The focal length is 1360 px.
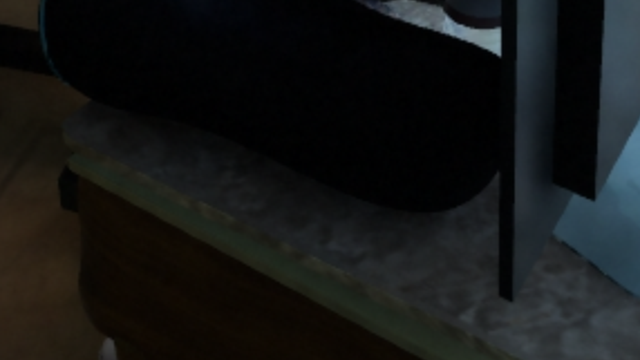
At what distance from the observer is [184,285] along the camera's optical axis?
1.224m

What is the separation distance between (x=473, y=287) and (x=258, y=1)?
0.280m

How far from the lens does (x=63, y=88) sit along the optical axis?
7.222 ft

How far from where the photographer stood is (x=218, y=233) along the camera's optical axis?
1138 mm

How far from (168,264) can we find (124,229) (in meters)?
0.054

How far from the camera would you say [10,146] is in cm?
208.9

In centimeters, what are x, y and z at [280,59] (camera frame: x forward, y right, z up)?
(105.2, -3.0, 9.3)

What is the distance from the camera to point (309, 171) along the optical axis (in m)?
1.097

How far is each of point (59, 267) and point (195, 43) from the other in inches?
34.79

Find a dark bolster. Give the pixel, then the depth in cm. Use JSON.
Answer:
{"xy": [325, 112], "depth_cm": 103.9}

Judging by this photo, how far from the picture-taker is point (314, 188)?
1.156 meters

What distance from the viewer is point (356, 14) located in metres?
1.088

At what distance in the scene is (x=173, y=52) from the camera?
1.086m

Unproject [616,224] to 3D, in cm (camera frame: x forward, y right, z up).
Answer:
(111.8, 23.7, -3.6)

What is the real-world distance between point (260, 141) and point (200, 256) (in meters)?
0.142
